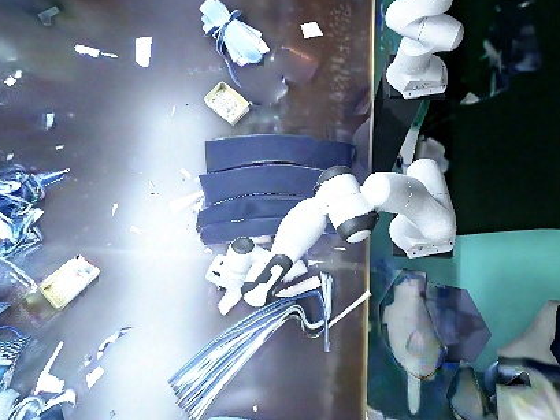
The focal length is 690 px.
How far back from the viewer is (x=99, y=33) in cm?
262.9

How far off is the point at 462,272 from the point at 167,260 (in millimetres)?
1483

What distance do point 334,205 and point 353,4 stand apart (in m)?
1.16

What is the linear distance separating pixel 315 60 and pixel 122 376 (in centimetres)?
132.2

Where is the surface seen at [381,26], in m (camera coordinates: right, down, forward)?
(0.525, -0.951, 3.590)

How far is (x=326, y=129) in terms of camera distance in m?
2.51

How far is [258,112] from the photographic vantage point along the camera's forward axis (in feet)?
8.30

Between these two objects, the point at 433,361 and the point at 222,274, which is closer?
the point at 222,274

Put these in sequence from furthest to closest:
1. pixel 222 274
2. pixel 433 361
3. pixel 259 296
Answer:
1. pixel 433 361
2. pixel 222 274
3. pixel 259 296

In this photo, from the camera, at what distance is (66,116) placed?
252.1 cm

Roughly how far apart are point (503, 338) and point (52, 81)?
2.19 meters

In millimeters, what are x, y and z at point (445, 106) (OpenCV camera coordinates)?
(810, -509, 3385)

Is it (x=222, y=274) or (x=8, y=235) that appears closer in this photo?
(x=222, y=274)

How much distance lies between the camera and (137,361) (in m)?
2.25

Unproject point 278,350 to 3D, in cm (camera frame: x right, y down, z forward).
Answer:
(-0.4, 46.2, 226.7)

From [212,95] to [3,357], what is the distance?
113.8 centimetres

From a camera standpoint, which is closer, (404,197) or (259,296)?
(404,197)

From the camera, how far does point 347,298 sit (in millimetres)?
2321

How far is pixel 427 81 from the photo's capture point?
247.8cm

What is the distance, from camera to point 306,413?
2206 millimetres

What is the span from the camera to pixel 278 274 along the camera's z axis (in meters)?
1.96

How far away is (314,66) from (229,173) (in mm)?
531

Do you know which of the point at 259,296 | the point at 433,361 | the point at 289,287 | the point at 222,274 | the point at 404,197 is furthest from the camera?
the point at 433,361
